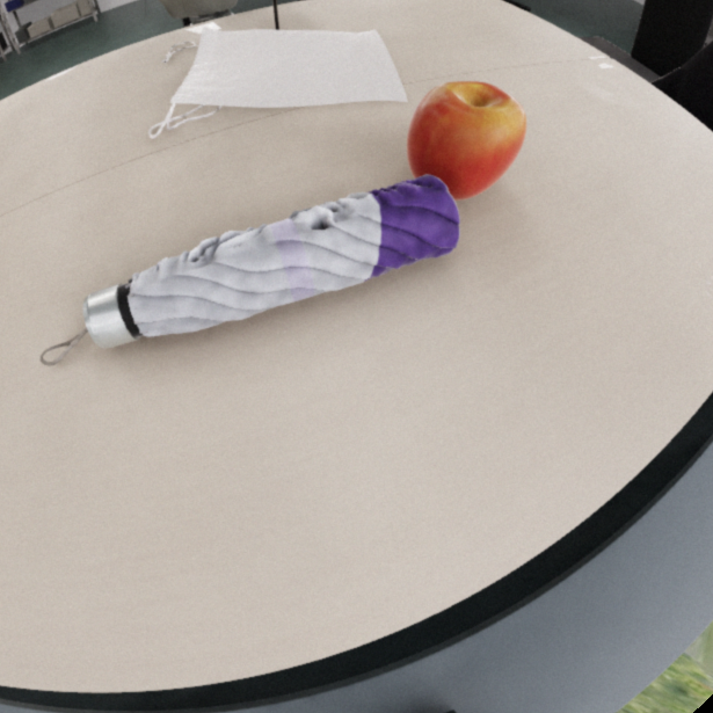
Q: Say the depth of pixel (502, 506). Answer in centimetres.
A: Roughly 19.6 centimeters.
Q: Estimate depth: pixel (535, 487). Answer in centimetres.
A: Roughly 19.9 centimeters.
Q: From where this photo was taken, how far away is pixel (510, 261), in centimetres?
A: Roughly 26.2 centimeters.
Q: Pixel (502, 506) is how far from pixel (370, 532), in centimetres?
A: Roughly 6.7 centimeters.
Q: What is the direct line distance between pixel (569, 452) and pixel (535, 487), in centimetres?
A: Roughly 2.9 centimeters.
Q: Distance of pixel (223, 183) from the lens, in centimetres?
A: Roughly 29.3 centimeters.
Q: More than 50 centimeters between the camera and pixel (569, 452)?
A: No.
